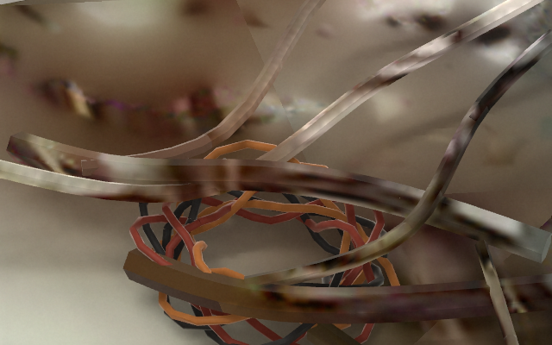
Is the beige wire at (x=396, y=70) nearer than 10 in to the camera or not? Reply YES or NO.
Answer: NO
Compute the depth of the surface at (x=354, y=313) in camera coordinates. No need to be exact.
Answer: approx. 21 in
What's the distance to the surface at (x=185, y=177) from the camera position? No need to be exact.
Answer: approx. 22 in
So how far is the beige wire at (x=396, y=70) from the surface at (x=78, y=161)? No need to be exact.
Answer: approx. 4 in
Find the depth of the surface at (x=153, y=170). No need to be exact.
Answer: approx. 22 in
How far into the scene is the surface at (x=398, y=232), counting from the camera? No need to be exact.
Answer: approx. 22 in
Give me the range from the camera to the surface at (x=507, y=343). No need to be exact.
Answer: approx. 21 in
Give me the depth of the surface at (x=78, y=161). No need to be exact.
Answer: approx. 22 in
